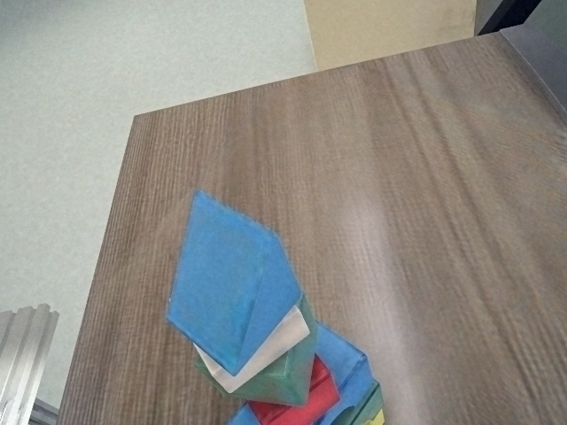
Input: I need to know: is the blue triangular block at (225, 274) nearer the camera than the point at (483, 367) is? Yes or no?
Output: Yes.
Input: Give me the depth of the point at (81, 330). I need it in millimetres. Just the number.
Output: 343
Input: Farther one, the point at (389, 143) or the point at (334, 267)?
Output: point at (389, 143)
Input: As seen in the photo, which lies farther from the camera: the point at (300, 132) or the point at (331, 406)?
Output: point at (300, 132)
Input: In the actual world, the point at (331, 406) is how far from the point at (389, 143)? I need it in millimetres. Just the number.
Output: 270
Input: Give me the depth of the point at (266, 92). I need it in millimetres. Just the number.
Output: 491
